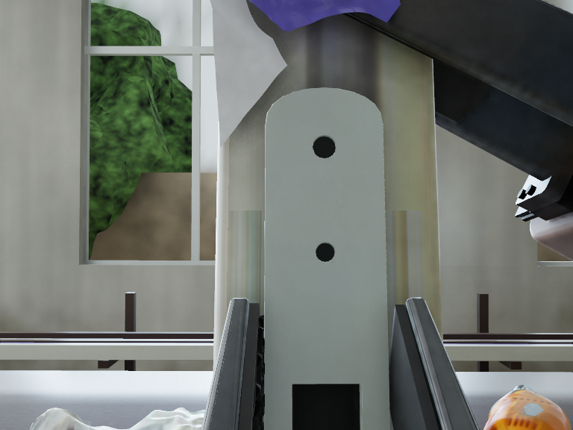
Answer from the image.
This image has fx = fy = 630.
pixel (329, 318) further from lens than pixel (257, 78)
No

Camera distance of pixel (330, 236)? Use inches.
5.5 in

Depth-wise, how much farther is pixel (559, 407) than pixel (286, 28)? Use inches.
25.6 in

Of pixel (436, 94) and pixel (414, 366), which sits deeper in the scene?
Pixel (436, 94)

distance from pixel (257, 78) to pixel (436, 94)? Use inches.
2.9 in

